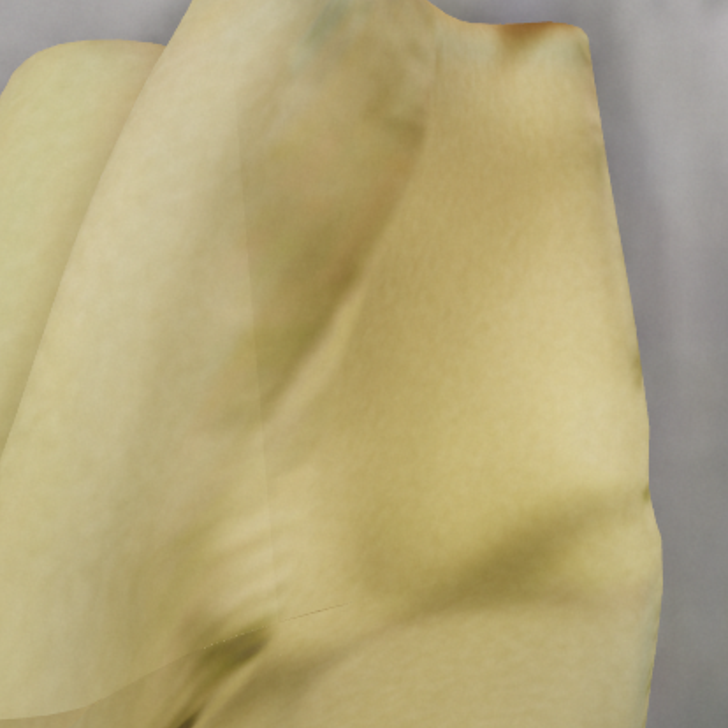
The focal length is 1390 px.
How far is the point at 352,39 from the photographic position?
104mm

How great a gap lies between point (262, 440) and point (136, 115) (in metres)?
0.03

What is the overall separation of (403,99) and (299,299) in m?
0.02

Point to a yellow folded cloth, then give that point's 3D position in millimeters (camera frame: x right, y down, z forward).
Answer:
[294,436], at (-5, 6, 108)

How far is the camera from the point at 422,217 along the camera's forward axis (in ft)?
0.38

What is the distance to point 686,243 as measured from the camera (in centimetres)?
17.8

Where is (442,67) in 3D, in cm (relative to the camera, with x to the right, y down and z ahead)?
(0.6, -2.4, 11.6)

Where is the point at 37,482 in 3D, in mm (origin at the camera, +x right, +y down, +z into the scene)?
(-22, 8, 94)

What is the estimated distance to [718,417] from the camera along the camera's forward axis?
0.18m

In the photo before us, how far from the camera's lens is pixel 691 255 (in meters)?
0.18

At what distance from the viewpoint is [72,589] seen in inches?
3.72

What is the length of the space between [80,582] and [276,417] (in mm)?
20

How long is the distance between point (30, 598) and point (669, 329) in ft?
0.36

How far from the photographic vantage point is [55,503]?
0.09 meters

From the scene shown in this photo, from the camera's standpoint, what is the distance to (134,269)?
0.10 meters
